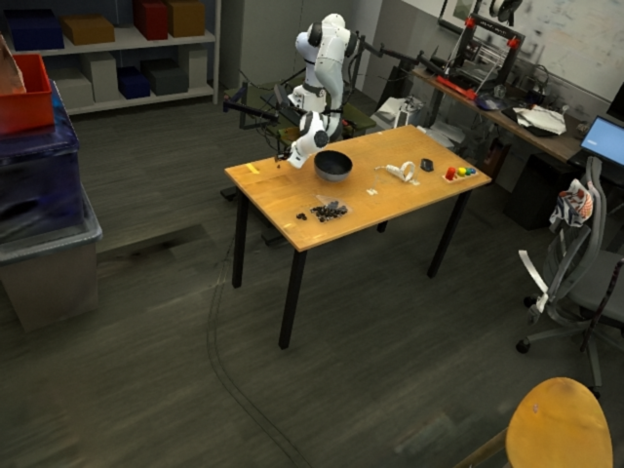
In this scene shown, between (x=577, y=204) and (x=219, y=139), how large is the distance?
2629 mm

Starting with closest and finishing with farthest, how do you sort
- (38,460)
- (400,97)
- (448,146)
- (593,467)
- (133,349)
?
1. (593,467)
2. (38,460)
3. (133,349)
4. (448,146)
5. (400,97)

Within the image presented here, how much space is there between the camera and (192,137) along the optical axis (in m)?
3.87

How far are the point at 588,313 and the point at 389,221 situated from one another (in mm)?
1375

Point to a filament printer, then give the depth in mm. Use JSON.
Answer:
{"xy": [483, 80], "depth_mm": 3379}

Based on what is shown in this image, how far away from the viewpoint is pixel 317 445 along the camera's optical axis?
2146mm

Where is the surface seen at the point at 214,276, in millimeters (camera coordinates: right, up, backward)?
(-533, -233, -2802)

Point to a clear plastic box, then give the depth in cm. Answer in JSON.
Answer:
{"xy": [337, 206], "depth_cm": 209.8}

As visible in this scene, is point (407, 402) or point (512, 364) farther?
point (512, 364)

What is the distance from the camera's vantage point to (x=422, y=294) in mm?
2938

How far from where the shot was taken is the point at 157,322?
2507 mm

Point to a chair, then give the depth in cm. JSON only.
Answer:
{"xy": [574, 273], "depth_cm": 227.7}

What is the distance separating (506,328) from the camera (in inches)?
111.69

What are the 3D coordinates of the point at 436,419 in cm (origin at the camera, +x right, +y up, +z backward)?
(56.7, -84.6, -232.6)

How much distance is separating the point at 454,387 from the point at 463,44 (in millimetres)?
2326

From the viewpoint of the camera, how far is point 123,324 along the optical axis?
246.7 cm

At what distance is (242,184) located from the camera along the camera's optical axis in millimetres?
2222

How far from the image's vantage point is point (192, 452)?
6.699ft

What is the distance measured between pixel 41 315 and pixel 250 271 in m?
1.05

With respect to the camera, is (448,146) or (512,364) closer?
(512,364)
